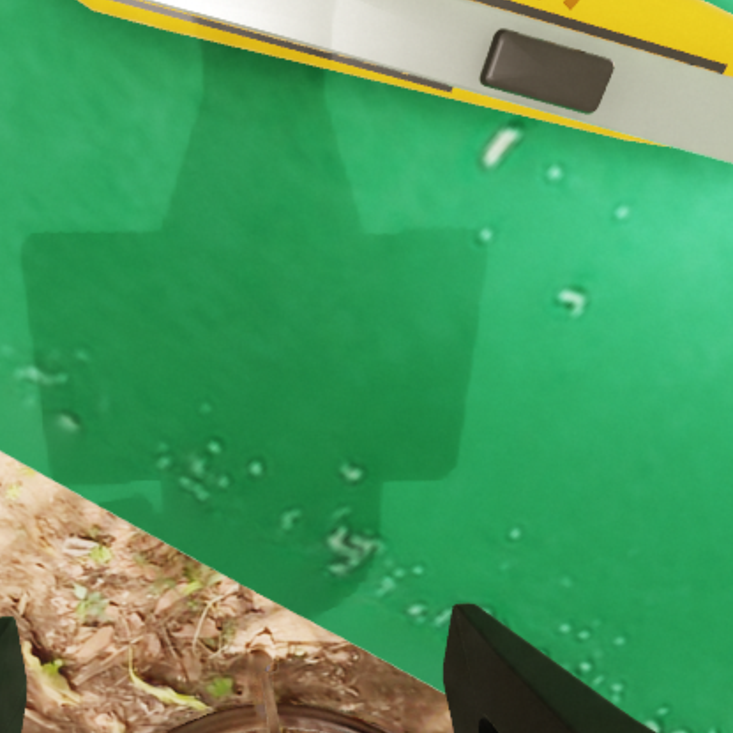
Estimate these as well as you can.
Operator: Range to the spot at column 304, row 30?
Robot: approx. 14.2 cm
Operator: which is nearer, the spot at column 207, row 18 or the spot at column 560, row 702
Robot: the spot at column 560, row 702
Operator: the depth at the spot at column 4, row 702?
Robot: approx. 8.8 cm
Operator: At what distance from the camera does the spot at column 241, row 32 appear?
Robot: approx. 13.9 cm
